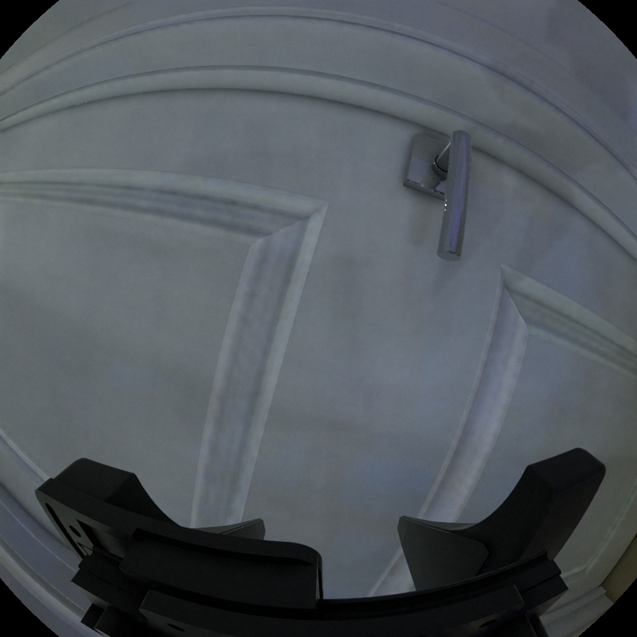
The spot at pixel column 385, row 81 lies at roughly 19.8 cm from the camera.
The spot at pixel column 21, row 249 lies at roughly 24.2 cm from the camera.
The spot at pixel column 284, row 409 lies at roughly 23.6 cm from the camera.
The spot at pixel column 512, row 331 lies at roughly 24.1 cm from the camera.
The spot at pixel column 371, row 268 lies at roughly 23.6 cm from the camera.
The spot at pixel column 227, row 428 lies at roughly 24.3 cm from the camera.
